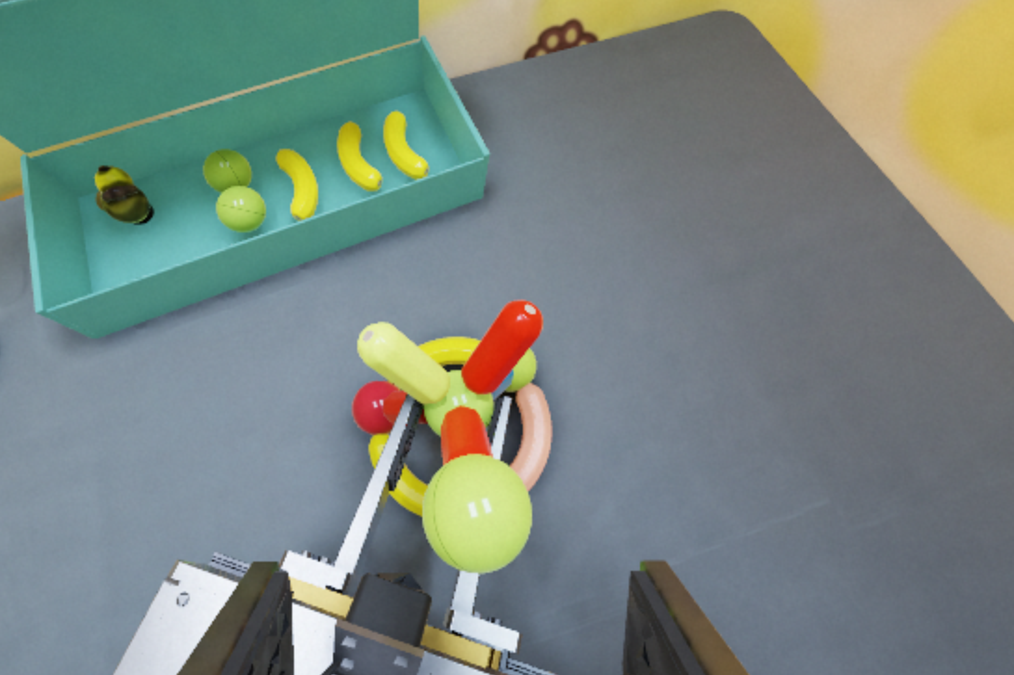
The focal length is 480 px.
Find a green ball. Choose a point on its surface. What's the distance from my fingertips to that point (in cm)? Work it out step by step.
Where the fingertips would meet: pixel (459, 628), depth ≈ 7.7 cm
Green ball: pixel (477, 516), depth ≈ 13.4 cm
Forward = object depth - fingertip depth = 13.4 - 7.7 = 5.7 cm
Right of the fingertips ≈ 0.6 cm
Down from the fingertips ≈ 0.7 cm
Total distance = √(forward² + right² + down²) = √(5.7² + 0.6² + 0.7²) = 5.8 cm
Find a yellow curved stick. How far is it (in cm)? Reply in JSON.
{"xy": [346, 138], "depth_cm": 38.1}
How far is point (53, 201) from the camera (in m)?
0.35
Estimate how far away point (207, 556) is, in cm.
28.9
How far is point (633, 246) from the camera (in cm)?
36.4
